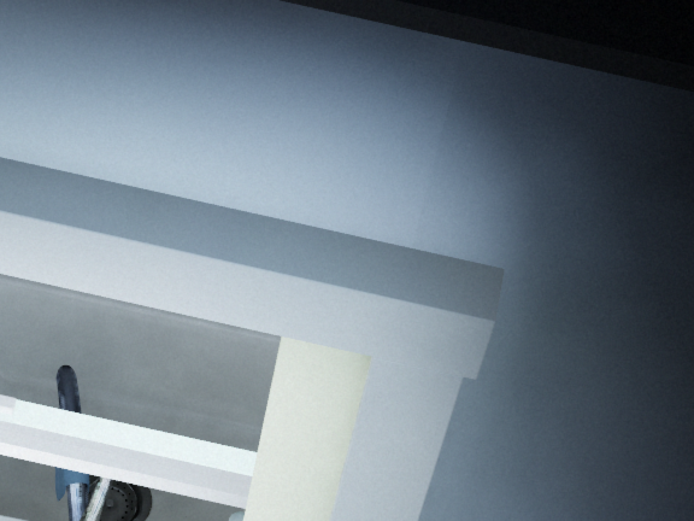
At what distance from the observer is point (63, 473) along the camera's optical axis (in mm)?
3458

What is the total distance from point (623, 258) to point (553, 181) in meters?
0.12

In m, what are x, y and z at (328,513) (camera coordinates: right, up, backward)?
(-0.019, -0.255, -2.633)

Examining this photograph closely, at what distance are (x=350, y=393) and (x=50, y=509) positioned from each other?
1.40 metres

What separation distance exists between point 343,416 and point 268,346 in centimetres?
127.0

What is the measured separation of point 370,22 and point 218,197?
0.29m

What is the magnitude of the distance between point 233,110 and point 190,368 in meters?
1.63

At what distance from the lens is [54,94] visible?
88.17 inches

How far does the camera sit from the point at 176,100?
221.8 cm

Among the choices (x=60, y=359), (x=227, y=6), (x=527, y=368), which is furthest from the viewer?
(x=60, y=359)

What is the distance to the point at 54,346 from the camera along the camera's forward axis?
12.571 feet

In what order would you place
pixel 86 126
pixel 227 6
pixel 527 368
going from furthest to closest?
pixel 527 368
pixel 86 126
pixel 227 6

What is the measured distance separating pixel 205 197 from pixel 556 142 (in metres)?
0.34

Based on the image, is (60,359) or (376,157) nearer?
(376,157)

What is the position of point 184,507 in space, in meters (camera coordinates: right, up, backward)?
(-0.236, -0.359, -3.801)

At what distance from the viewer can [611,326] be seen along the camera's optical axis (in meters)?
2.37

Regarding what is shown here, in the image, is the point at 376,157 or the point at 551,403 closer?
the point at 376,157

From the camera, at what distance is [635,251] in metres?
2.27

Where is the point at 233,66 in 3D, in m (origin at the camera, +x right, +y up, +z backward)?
(-0.095, 0.161, -2.170)

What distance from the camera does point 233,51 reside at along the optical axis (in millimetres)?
2154

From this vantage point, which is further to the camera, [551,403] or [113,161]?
[551,403]

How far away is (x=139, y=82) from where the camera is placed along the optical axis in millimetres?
2207

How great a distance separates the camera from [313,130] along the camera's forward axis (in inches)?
87.35
